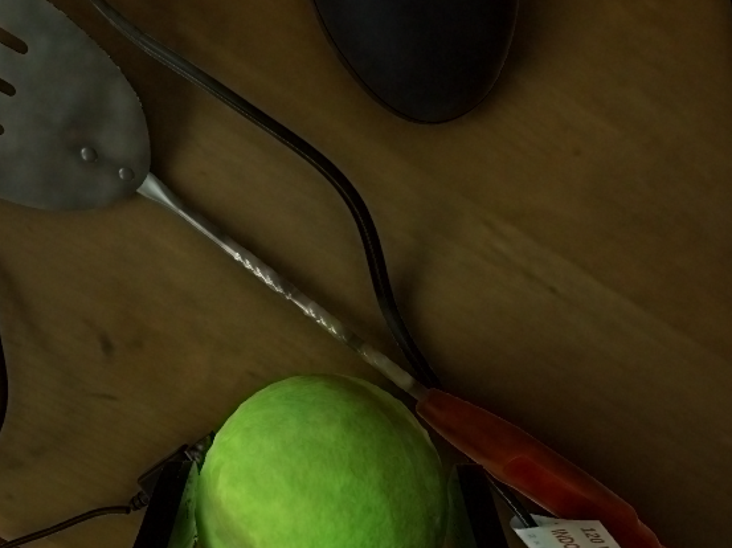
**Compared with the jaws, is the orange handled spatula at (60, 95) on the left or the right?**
It's left for the orange handled spatula.

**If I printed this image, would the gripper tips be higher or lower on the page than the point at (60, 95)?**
In the image, the gripper tips appear lower than the point at (60, 95).

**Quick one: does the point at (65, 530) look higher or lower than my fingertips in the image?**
The point at (65, 530) is lower in the image.

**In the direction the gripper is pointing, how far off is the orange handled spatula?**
That'd be 7.0 centimeters.

